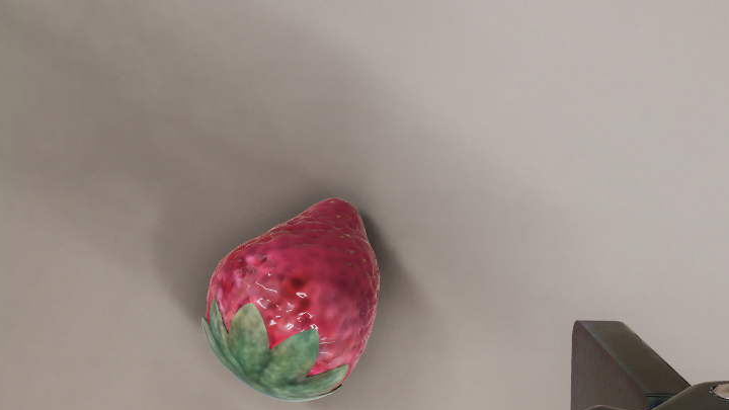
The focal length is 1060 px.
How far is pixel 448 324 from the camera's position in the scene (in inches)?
8.40

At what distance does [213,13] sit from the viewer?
203mm

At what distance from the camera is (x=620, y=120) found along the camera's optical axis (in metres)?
0.207

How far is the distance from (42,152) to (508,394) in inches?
4.12

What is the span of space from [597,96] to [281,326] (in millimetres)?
77

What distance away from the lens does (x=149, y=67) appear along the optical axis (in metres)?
0.204

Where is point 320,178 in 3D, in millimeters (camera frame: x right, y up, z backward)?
(-9, 5, -208)

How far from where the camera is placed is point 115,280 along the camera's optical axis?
0.692 feet

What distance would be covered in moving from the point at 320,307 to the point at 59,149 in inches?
2.56

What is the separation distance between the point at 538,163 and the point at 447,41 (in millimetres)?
30

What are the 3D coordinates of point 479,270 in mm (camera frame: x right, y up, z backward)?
(23, -13, -212)

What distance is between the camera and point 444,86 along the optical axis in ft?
0.674

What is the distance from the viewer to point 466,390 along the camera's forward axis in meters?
0.216

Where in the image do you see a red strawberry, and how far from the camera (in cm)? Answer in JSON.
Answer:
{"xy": [318, 296], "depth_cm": 18.0}

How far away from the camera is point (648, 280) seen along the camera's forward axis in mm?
213
